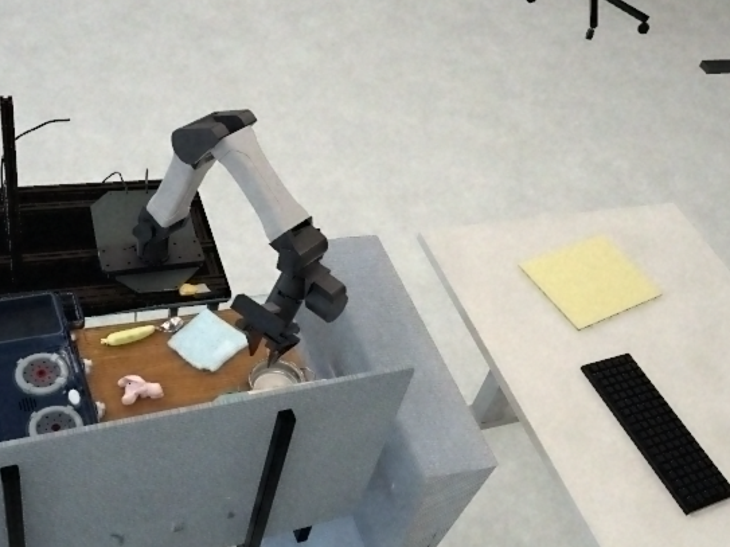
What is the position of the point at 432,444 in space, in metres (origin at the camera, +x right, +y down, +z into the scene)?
(0.115, 0.291, 1.569)

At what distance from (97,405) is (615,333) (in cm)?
109.6

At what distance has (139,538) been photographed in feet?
4.685

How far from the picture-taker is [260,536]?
1.535m

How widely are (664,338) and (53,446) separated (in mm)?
1362

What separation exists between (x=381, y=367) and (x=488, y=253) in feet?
1.748

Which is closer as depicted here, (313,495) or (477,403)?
(313,495)

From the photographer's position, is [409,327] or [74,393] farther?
[409,327]

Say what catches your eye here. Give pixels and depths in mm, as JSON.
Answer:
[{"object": "computer keyboard", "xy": [625, 397], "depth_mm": 1850}, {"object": "spoon", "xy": [135, 333], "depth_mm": 1673}, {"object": "blue cloth", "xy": [195, 347], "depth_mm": 1694}, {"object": "pink toy", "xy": [152, 390], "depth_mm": 1594}, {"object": "dark blue toy stove", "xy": [36, 351], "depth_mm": 1571}]

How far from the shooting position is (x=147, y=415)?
1.210 meters

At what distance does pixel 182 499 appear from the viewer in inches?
54.78

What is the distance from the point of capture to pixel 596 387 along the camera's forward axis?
6.122 ft

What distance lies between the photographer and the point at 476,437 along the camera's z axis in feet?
5.104

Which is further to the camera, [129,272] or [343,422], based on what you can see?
[129,272]

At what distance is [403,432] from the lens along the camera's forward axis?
5.259ft

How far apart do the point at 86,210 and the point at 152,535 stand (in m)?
0.796

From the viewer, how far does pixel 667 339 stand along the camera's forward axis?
2.027m

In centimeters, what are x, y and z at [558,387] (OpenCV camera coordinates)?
(39.1, 23.0, 185.5)
